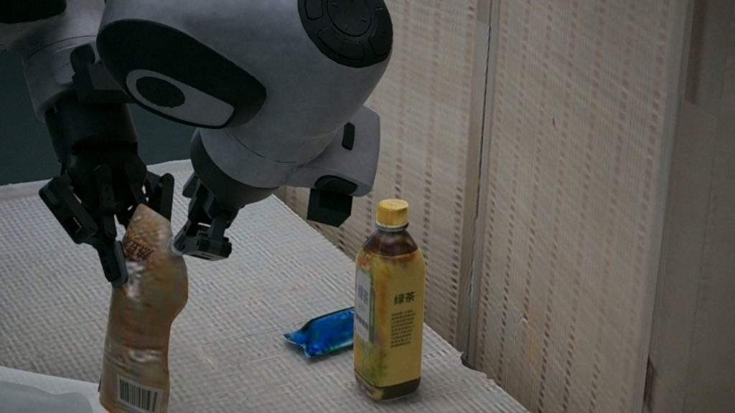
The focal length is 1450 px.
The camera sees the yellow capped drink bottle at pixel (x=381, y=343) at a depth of 1.44 m.
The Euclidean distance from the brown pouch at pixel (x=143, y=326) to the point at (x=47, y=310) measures 0.44 m.
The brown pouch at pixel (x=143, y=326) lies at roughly 1.24 m from the camera.
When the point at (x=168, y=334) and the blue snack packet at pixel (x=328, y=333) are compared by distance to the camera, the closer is the point at (x=168, y=334).
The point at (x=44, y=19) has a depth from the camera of 1.26 m.
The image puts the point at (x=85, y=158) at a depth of 1.27 m.
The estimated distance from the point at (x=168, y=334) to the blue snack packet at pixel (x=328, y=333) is 0.34 m.
